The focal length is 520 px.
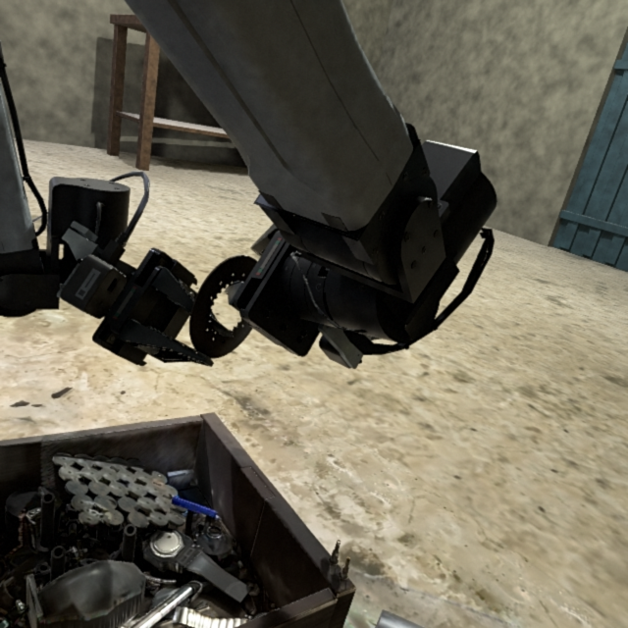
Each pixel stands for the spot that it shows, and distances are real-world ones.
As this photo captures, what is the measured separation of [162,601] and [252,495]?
0.423ft

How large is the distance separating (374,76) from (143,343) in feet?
1.05

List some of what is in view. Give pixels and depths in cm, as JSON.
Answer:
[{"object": "wristwatch", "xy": [168, 542], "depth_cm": 54.5}, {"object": "dark round sprocket", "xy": [202, 335], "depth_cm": 44.8}]

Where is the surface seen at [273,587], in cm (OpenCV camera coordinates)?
(-4.2, 28.0, 53.5)

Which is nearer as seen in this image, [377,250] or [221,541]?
[377,250]

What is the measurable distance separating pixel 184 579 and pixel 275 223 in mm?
429

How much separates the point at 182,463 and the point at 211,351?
0.889 ft

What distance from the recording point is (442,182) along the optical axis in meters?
0.32

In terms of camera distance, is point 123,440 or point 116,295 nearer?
point 116,295

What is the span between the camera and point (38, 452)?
55.5 centimetres

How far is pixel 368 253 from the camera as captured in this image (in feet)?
0.78

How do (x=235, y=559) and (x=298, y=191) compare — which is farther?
(x=235, y=559)

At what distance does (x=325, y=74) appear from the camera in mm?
184

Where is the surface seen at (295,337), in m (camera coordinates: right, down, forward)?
(-0.014, 0.018, 0.400)

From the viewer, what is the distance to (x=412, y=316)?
0.31m

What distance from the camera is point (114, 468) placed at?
1.947ft

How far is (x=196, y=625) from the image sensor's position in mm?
478

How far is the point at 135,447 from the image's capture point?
2.047 feet
